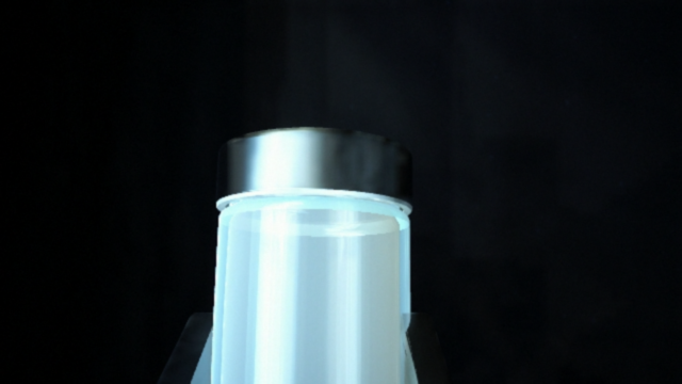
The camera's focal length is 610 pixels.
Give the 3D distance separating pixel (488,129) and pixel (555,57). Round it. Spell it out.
four centimetres
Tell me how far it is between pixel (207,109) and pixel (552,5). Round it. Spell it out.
fourteen centimetres
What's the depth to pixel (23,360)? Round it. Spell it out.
twenty centimetres
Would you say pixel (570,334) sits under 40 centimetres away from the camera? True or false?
true
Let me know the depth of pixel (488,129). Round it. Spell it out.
twenty-two centimetres
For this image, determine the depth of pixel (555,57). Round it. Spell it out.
twenty-three centimetres
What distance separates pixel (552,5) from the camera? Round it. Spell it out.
twenty-three centimetres
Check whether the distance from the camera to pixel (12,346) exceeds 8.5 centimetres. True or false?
true
